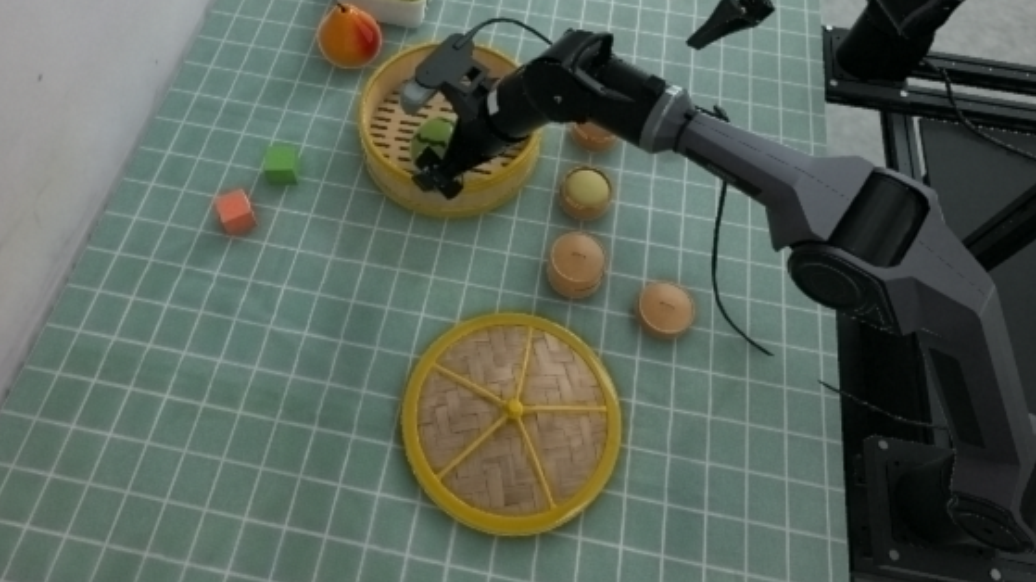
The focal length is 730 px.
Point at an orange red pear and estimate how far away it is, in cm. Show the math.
Location: (340, 39)
Opposite edges: (328, 16), (372, 60)
Span in the image = sqrt((372 - 328)^2 + (60 - 16)^2) = 62 px
Actual span: about 7.8 cm
Depth = focal length * actual span / span in the image = 730 * 7.8 / 62 = 91.8 cm
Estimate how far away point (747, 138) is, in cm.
54.0
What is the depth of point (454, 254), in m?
0.841
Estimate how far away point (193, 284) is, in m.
0.812
